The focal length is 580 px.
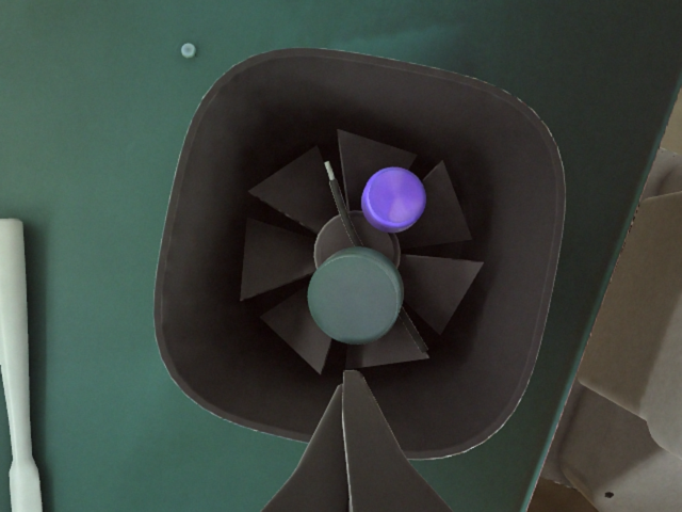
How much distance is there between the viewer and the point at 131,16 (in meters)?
0.314

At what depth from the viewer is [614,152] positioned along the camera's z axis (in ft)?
1.012

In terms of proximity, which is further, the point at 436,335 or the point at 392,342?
the point at 436,335

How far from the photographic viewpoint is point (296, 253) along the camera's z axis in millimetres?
265

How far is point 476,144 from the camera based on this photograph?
262 mm

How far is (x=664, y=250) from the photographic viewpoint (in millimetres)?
413

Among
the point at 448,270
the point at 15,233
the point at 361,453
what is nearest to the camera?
the point at 361,453

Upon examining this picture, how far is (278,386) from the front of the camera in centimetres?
25.8

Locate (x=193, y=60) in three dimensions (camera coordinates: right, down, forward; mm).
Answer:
(-80, -106, 313)

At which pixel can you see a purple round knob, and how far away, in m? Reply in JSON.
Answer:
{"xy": [401, 195], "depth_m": 0.240}

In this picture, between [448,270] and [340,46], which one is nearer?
[448,270]

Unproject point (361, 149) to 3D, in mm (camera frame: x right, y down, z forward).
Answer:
(9, -48, 260)

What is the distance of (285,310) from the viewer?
0.272 meters

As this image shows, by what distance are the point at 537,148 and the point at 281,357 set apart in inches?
6.16

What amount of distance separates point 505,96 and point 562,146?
116mm

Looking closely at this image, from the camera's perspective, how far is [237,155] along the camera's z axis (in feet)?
0.869

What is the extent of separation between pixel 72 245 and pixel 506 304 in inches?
9.00

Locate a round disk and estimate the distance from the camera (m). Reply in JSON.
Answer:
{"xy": [367, 292], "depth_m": 0.232}

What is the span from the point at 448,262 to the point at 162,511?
0.206 meters
